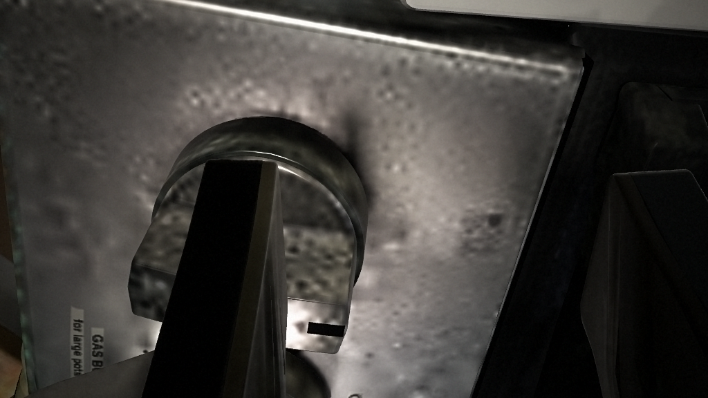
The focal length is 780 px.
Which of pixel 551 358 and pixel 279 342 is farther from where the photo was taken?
pixel 551 358

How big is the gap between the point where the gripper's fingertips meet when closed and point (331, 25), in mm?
97

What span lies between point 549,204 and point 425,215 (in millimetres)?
32

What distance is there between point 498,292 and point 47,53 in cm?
12.7

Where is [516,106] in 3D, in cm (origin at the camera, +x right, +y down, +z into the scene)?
(3.7, -2.1, 17.7)

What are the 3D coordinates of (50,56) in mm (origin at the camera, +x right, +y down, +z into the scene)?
(-70, -33, 179)

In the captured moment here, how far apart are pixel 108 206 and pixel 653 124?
13.4cm

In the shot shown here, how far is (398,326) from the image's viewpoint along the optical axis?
216mm

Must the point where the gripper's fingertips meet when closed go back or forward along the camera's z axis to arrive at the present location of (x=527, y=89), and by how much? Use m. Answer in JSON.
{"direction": "forward", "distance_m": 0.091}

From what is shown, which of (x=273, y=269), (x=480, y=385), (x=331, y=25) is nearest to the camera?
(x=273, y=269)

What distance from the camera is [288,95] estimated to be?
7.08 inches

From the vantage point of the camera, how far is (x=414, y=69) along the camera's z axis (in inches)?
6.84

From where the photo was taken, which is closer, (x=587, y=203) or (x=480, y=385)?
(x=587, y=203)

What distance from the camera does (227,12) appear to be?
0.170m

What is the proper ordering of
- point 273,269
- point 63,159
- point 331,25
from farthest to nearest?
point 63,159 > point 331,25 > point 273,269

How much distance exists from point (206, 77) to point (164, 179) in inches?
1.23

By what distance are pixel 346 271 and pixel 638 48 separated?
84 millimetres

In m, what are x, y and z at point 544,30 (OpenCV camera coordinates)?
(0.044, -0.039, 0.181)

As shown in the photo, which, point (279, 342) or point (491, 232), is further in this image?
point (491, 232)

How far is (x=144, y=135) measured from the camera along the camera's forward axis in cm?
18.9

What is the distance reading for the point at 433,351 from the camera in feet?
0.721

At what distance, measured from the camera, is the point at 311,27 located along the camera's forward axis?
17.1cm

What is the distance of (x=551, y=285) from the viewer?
0.221 metres

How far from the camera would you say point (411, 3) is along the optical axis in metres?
0.166

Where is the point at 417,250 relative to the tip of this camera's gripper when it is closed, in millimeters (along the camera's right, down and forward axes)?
(7, 10, 118)

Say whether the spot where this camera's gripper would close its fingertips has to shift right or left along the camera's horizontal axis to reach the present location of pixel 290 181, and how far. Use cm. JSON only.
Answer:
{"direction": "left", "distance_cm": 2.3}

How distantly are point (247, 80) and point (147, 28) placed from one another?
0.025 m
